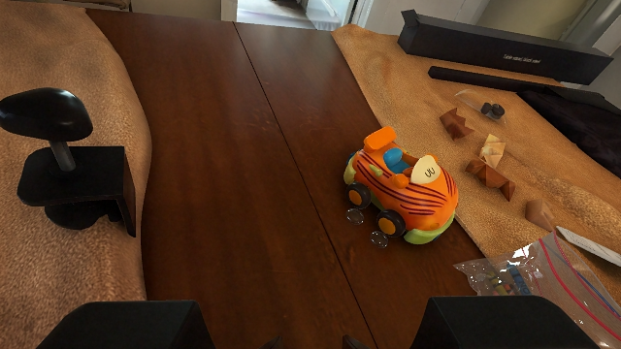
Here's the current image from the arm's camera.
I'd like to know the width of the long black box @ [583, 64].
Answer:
Approximately 0.087 m
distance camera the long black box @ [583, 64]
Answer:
Approximately 0.762 m
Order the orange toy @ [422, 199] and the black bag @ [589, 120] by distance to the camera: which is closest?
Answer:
The orange toy
